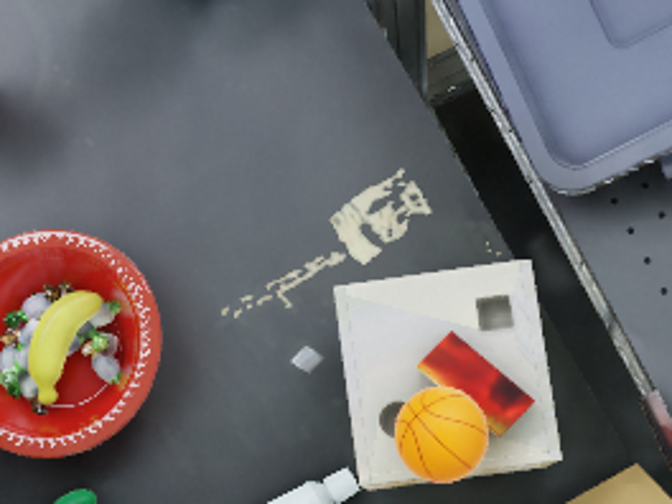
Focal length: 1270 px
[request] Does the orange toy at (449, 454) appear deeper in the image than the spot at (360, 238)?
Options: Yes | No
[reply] No
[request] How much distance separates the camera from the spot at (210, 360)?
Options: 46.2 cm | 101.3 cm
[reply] 101.3 cm
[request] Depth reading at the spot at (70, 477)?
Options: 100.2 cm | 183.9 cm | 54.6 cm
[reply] 100.2 cm
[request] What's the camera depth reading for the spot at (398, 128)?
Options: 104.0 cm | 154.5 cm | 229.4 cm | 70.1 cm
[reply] 104.0 cm
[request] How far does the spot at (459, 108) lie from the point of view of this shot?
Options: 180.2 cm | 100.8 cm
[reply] 180.2 cm
